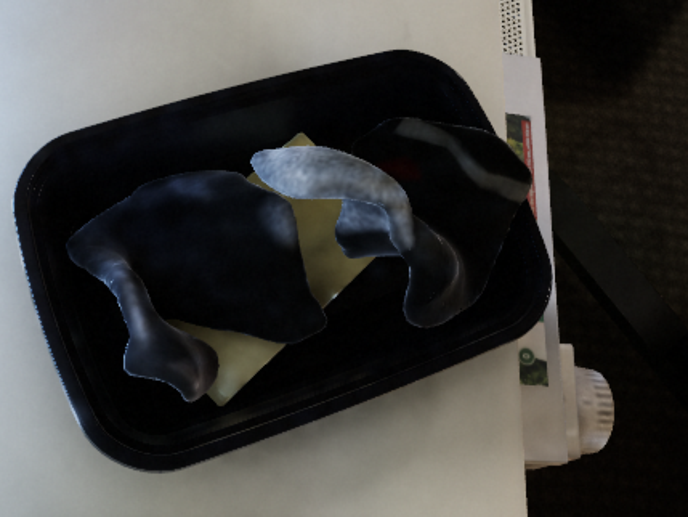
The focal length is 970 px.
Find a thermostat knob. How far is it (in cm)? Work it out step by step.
Pixel: (600, 415)
Endpoints: (592, 369), (598, 450)
Size in the image = √((598 − 592)² + (450 − 369)²) = 81 px
Physical size ≈ 5.6 cm
Distance = focal length × physical size ÷ size in the image = 970 × 5.6 ÷ 81 = 67.1 cm
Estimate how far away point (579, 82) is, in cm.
151.9
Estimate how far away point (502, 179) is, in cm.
44.2
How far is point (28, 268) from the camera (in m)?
0.389
